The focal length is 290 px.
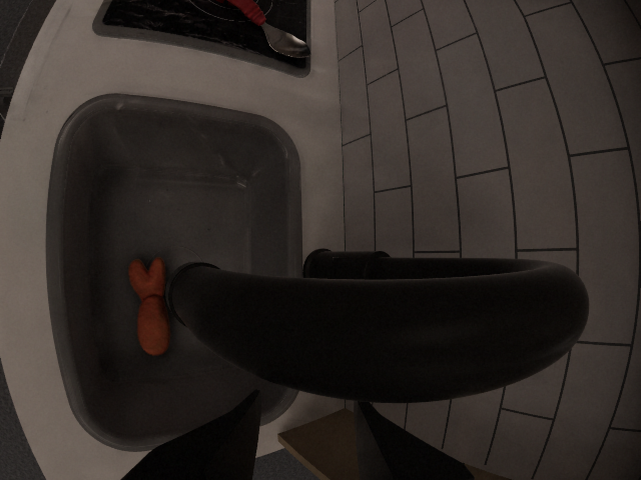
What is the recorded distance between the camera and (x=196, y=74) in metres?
0.177

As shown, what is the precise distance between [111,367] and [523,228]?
31.5 cm

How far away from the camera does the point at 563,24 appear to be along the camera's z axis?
0.094 m

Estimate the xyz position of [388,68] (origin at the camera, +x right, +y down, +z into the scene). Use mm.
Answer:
(57, -145, 211)

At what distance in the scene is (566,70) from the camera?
0.101m

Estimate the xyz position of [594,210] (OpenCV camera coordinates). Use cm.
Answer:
(13.9, -1.5, 10.0)

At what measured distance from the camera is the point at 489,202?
15.2 centimetres

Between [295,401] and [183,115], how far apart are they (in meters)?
0.239

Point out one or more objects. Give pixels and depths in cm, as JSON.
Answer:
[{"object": "orange toy", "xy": [149, 327], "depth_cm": 18.8}, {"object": "spoon", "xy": [272, 36], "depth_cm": 20.9}]

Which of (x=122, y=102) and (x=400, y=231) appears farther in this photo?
(x=400, y=231)

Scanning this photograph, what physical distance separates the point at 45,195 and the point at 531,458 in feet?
1.113

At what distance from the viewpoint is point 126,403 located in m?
0.165

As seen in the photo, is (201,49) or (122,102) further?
(201,49)

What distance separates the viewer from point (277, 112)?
21.9cm

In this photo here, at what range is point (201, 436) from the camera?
7.7 centimetres

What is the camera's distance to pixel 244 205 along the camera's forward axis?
26.8 cm

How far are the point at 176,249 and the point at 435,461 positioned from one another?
23.5 cm

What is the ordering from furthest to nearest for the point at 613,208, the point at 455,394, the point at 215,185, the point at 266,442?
the point at 215,185, the point at 266,442, the point at 613,208, the point at 455,394
